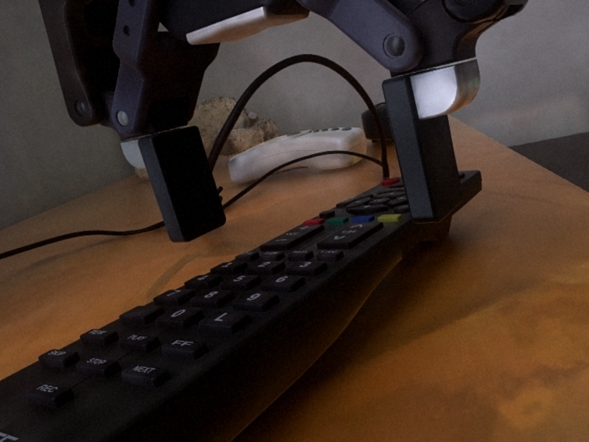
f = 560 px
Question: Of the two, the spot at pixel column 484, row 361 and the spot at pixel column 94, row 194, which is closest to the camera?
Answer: The spot at pixel column 484, row 361

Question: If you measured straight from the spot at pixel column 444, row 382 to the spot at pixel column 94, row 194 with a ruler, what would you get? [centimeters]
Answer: 70.5 centimeters

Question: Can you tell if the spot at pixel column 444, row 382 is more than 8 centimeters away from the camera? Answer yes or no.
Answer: Yes

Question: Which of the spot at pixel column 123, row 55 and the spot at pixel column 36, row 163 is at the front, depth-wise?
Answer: The spot at pixel column 123, row 55

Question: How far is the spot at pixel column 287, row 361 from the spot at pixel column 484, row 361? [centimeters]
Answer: 4.9 centimeters

